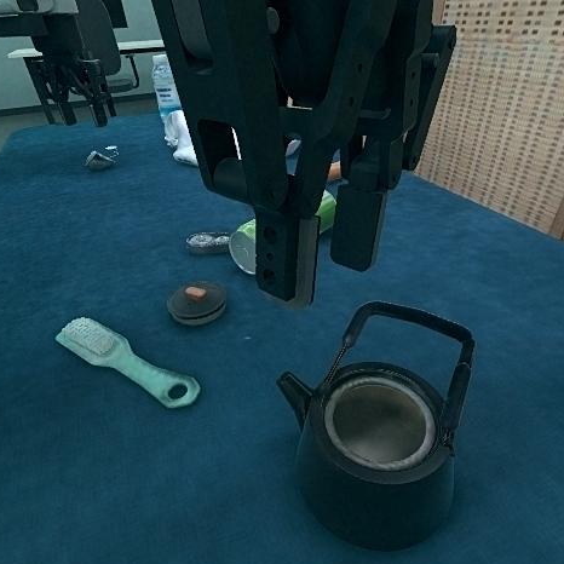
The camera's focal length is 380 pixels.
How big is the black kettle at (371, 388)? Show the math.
Physical size ≈ 14.1 cm
Opposite edges: (348, 543), (385, 302)
Apparent size = √((385 - 348)² + (543 - 302)²) = 244 px
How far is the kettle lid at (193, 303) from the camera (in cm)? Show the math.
Physical size ≈ 5.7 cm
Opposite edges: (167, 303), (225, 303)
Apparent size = 225 - 167 = 58 px
Depth = focal length · physical size / apparent size = 380 · 5.7 / 58 = 37.3 cm
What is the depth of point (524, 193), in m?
0.818
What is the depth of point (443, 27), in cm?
15.8
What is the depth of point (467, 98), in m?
0.887
